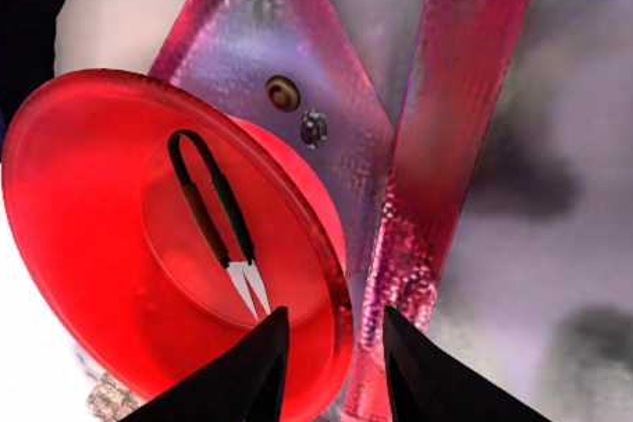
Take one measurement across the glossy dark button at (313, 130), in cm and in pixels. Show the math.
True span ≈ 1.5 cm
Endpoints: (313, 108), (313, 148)
Apparent span = 148 - 108 = 40 px
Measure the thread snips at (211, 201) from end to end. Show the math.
True span ≈ 8.0 cm
Endpoints: (178, 129), (249, 282)
Apparent span = sqrt((249 - 178)^2 + (282 - 129)^2) = 169 px
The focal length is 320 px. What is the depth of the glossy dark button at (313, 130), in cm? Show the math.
Distance from the camera = focal length * true span / apparent span = 320 * 1.5 / 40 = 12.0 cm
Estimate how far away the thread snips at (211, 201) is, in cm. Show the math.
Distance from the camera = focal length * true span / apparent span = 320 * 8.0 / 169 = 15.1 cm
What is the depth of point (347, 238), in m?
0.146
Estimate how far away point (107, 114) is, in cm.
12.1
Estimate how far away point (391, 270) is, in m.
0.143
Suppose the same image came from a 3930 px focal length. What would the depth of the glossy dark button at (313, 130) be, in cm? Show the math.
Distance from the camera = focal length * true span / apparent span = 3930 * 1.5 / 40 = 147.4 cm
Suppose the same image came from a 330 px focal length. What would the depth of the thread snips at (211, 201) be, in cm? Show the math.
Distance from the camera = focal length * true span / apparent span = 330 * 8.0 / 169 = 15.6 cm
